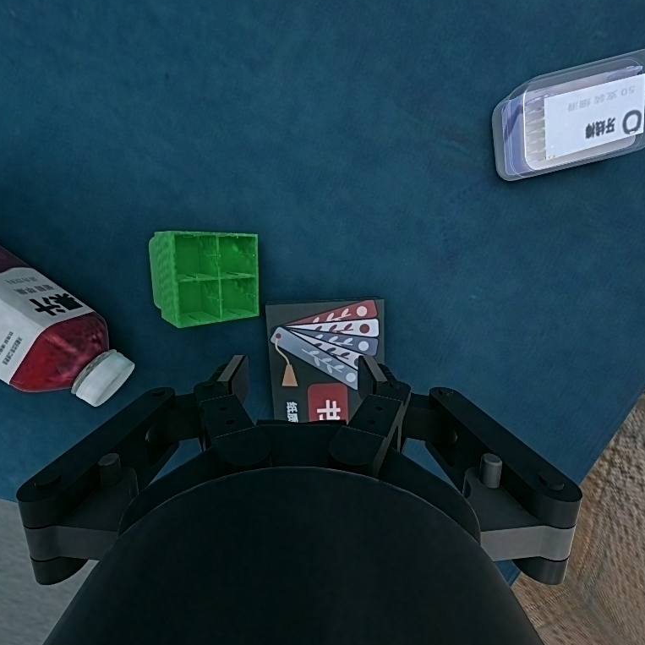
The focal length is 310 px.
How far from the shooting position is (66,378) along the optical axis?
0.211 metres

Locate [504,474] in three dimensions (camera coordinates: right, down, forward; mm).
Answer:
(49, 41, 88)

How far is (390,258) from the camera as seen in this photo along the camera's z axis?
0.253 m

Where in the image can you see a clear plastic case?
(565,120)

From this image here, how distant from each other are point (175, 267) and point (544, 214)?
281mm

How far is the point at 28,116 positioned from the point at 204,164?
0.133 metres

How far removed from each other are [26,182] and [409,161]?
0.297 m

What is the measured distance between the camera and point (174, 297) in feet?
0.638

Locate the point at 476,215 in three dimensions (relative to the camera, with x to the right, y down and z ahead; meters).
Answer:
(0.121, -0.086, 0.249)

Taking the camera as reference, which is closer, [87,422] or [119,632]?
[119,632]

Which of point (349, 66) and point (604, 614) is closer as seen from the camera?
point (349, 66)

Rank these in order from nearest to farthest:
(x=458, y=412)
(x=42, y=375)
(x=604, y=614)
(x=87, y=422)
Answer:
1. (x=458, y=412)
2. (x=42, y=375)
3. (x=87, y=422)
4. (x=604, y=614)

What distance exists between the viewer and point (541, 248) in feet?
0.848

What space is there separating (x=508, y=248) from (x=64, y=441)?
0.429 meters

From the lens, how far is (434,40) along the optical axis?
8.54 inches

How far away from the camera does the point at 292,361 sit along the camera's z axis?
0.821 feet

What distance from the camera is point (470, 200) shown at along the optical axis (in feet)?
0.807

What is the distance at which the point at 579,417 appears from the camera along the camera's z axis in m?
0.299
